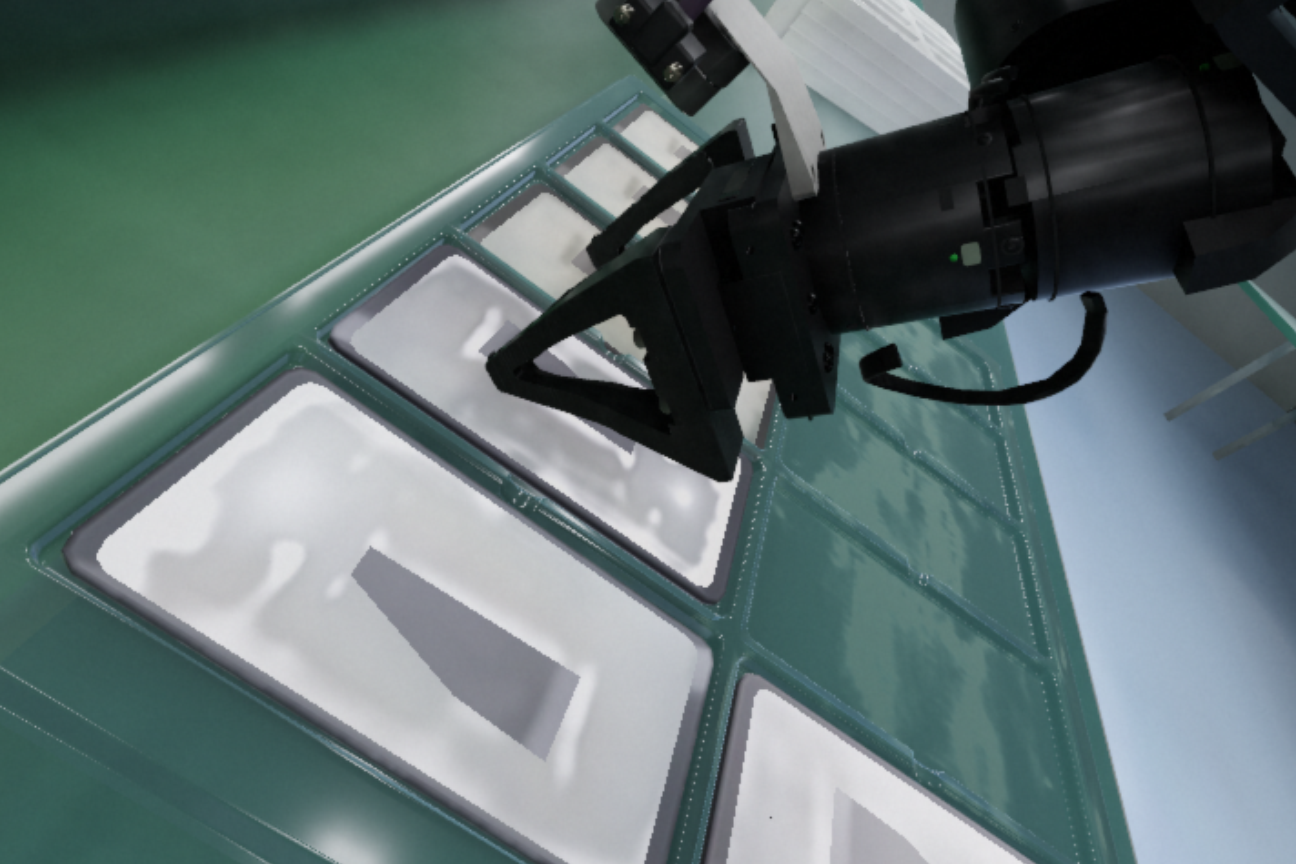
Lengthwise, the rectangular panel at pixel column 561, row 653 comes in at around 17.3 centimeters.
In the comparison between the clear plastic tray at pixel column 869, row 522 and the rectangular panel at pixel column 561, row 653, the closer to the camera is the rectangular panel.
Width-wise, the rectangular panel at pixel column 561, row 653 comes in at 8.4 centimeters.
